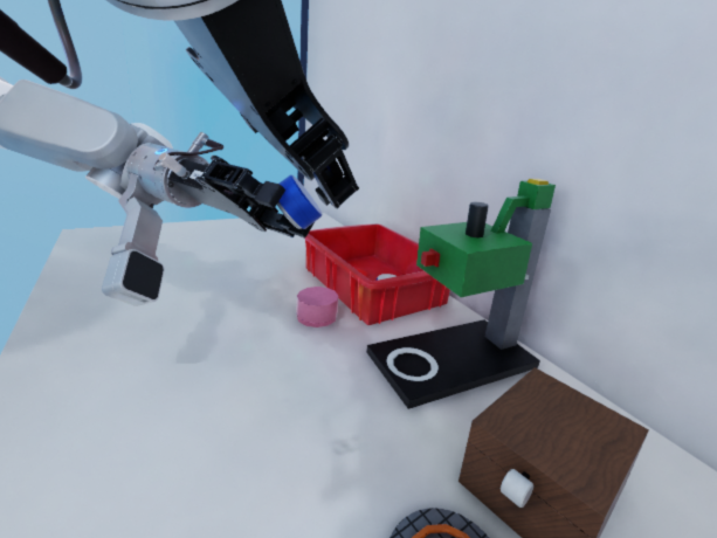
Q: Taking depth into account, what's the distance between the case at (543, 473) and the short blue cylinder at (301, 199) in inches? Digits only.
A: 10.5
Q: In this picture, how far from the camera is the short blue cylinder at (301, 199) in inches? Digits only.
A: 11.7
Q: Find the distance between the stand at (478, 349) and the camera. (Unit: inches) Digits only.
A: 19.5
Q: Depth check: is the case at (543, 473) in front of pixel (654, 54) from the camera's point of view?
A: yes
Q: Estimate, in the real 3D scene, the distance from pixel (176, 485) to the stand at (478, 349). (Unit: inches) Digits only.
A: 14.1
